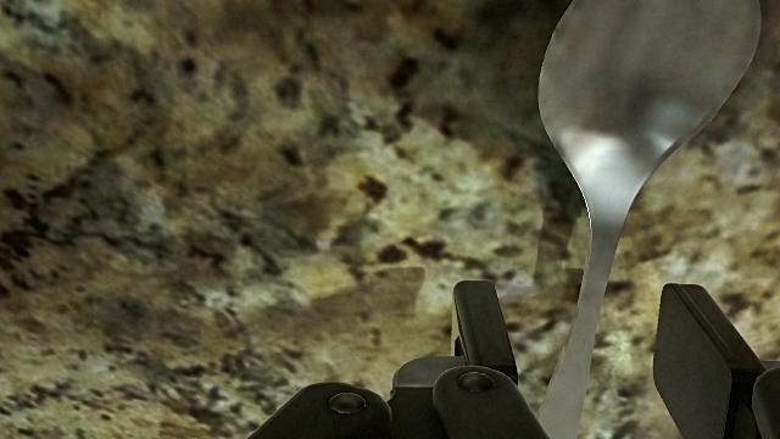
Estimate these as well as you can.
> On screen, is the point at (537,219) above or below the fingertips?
above
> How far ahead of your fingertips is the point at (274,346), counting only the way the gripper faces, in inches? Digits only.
1.2
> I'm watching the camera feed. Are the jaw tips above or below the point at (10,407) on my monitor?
above
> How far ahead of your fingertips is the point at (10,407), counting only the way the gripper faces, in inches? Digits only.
1.5
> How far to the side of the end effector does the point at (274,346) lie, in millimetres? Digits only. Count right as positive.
-63
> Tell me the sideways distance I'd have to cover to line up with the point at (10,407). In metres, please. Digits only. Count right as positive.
-0.133
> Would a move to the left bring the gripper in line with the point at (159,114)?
yes
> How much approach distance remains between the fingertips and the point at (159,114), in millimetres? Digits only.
6
